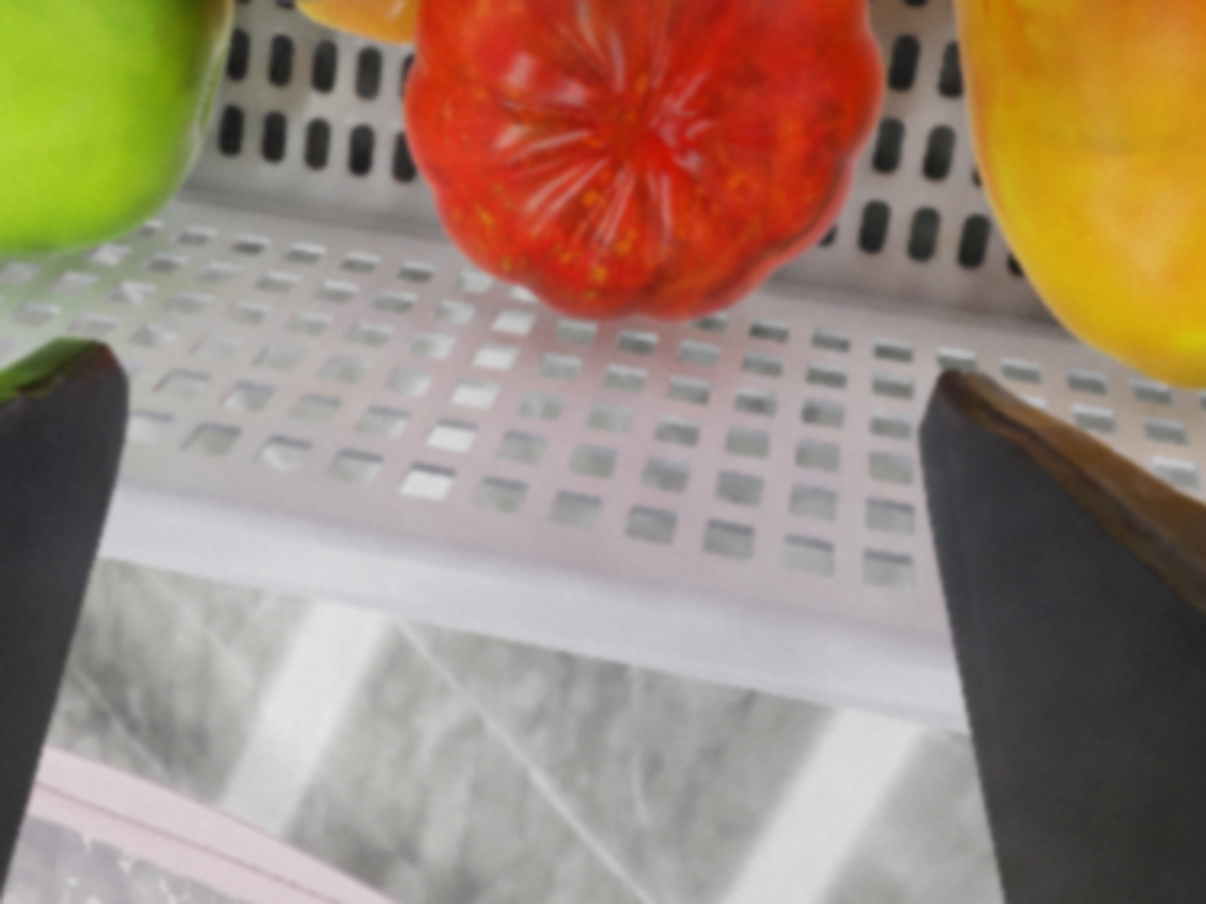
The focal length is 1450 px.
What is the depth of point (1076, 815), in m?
0.11
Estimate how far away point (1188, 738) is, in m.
0.09
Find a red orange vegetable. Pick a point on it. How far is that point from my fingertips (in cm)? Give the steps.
Where the fingertips would meet: pixel (520, 345), depth ≈ 14.6 cm
Red orange vegetable: pixel (630, 59), depth ≈ 22.2 cm
Forward = object depth - fingertip depth = 22.2 - 14.6 = 7.6 cm
Right of the fingertips ≈ 1.6 cm
Down from the fingertips ≈ -4.3 cm
Total distance = sqrt(forward^2 + right^2 + down^2) = sqrt(7.6^2 + 1.6^2 + (-4.3)^2) = 8.9 cm
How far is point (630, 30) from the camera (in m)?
0.22
